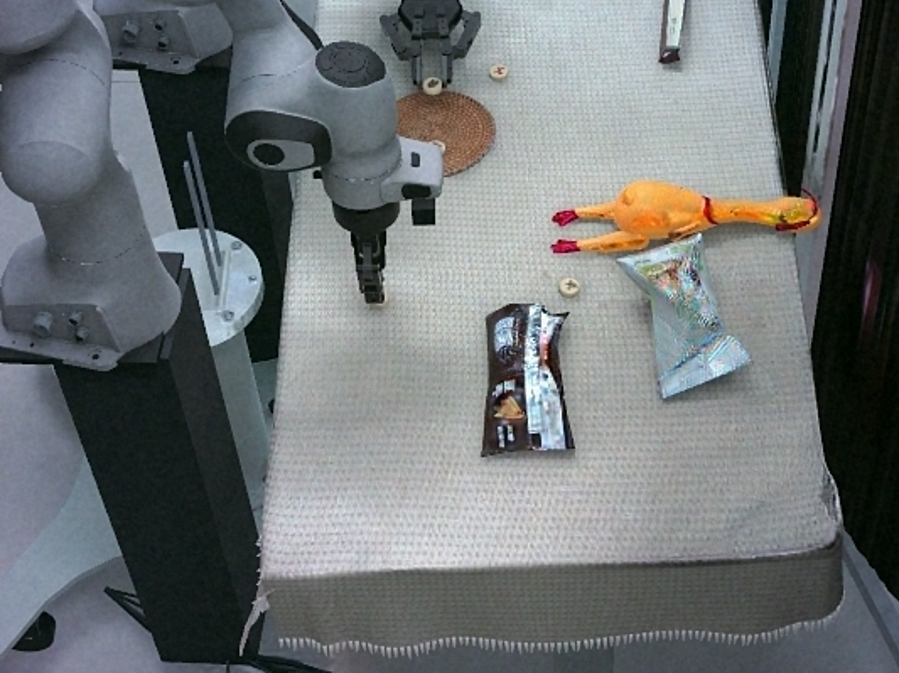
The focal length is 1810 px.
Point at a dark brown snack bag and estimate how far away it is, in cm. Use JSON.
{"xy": [522, 351], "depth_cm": 203.7}
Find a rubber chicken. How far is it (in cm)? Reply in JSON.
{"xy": [655, 199], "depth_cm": 214.0}
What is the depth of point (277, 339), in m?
2.85
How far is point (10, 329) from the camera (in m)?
2.09
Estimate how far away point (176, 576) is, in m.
2.45
